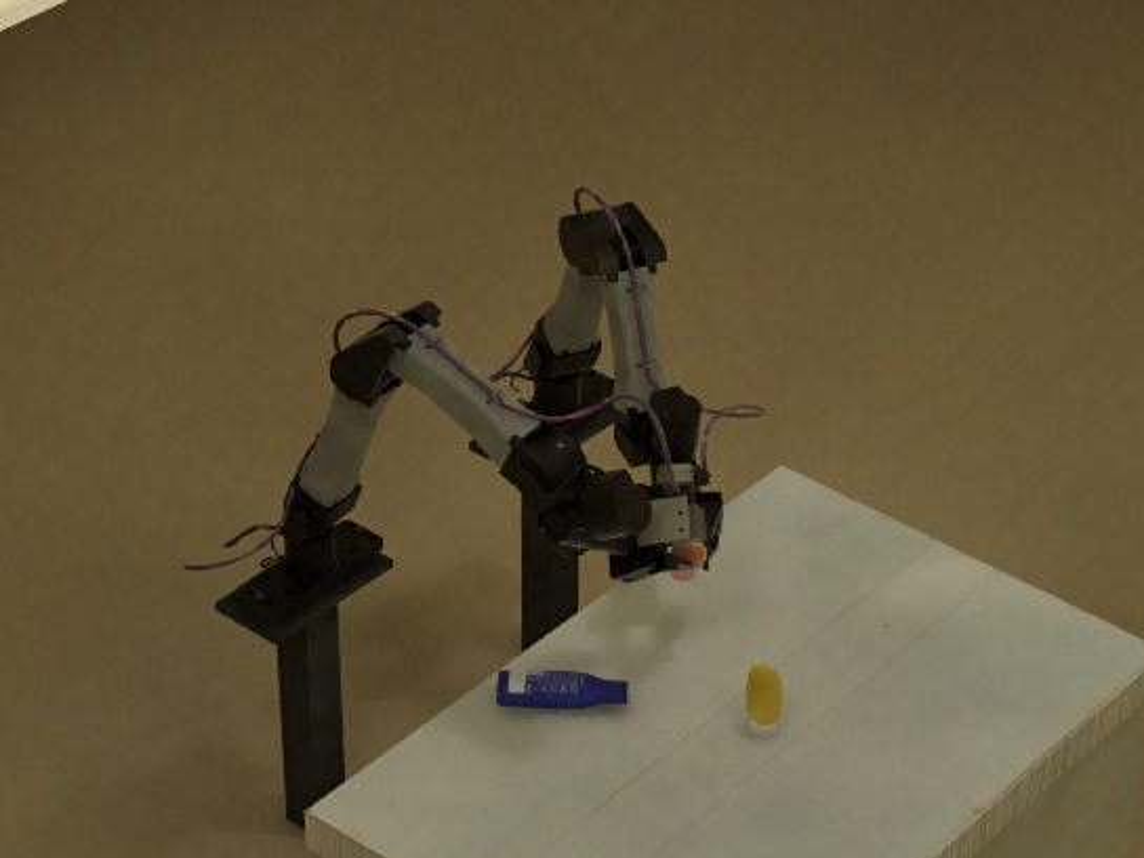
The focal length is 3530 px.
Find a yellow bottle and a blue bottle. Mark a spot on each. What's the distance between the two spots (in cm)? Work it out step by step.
Yellow bottle: at (756, 705), depth ≈ 415.4 cm
Blue bottle: at (520, 686), depth ≈ 419.8 cm
Difference across the image ≈ 28.0 cm
Depth difference = 419.8 - 415.4 = 4.4 cm
Straight-line distance = √(difference across the image² + depth difference²) = √(28.0² + 4.4²) = 28.3 cm
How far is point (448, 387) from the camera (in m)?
4.028
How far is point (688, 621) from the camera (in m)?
4.357
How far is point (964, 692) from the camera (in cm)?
425.7
